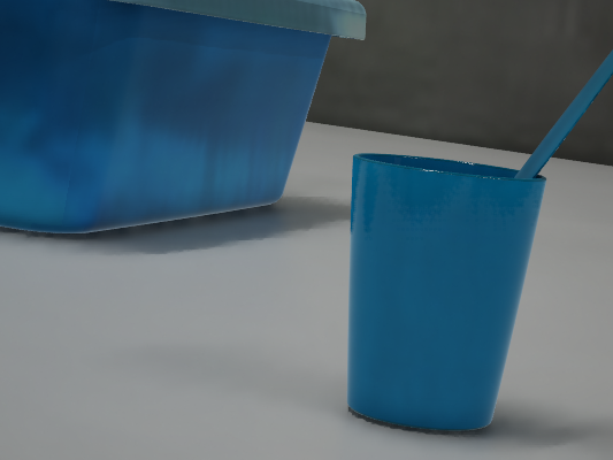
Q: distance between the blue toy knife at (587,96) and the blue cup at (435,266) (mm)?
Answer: 50 mm
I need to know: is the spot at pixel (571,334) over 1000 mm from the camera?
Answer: no
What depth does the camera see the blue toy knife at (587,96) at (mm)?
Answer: 354 mm
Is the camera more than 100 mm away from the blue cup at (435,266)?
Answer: yes
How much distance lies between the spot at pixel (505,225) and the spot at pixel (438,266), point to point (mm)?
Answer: 16 mm
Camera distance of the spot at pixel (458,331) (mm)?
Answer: 344 mm
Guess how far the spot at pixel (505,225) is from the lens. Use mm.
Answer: 343 mm
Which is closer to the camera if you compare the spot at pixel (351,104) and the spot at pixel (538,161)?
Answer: the spot at pixel (538,161)
